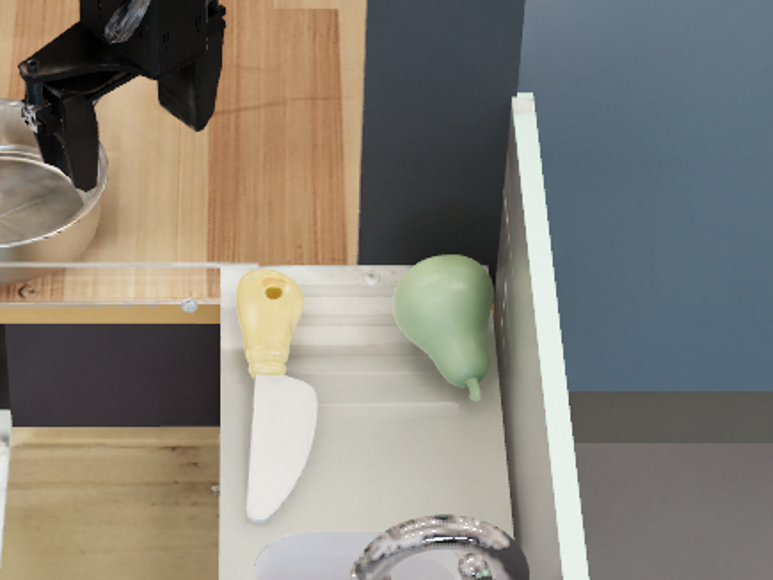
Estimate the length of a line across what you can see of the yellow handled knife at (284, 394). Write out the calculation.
Real span: about 2.4 cm
Endpoints: (254, 396), (316, 393)
Span in pixels = sqrt((316 - 254)^2 + (396 - 393)^2) = 62 px
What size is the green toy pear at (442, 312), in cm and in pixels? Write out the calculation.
Real span: about 4.6 cm
Endpoints: (439, 371), (445, 254)
Span in pixels = sqrt((445 - 439)^2 + (371 - 254)^2) = 117 px
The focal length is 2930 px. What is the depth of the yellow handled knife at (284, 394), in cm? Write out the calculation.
Distance from the camera = focal length * real span / span in pixels = 2930 * 2.4 / 62 = 113.4 cm
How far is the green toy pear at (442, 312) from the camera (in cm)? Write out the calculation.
Distance from the camera = focal length * real span / span in pixels = 2930 * 4.6 / 117 = 115.2 cm
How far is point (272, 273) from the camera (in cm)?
118.2
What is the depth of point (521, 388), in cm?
110.7
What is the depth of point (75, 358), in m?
1.240
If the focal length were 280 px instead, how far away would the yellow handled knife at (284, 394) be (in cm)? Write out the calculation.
Distance from the camera = focal length * real span / span in pixels = 280 * 2.4 / 62 = 10.8 cm
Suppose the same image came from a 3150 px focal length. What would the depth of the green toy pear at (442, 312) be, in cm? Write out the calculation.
Distance from the camera = focal length * real span / span in pixels = 3150 * 4.6 / 117 = 123.8 cm
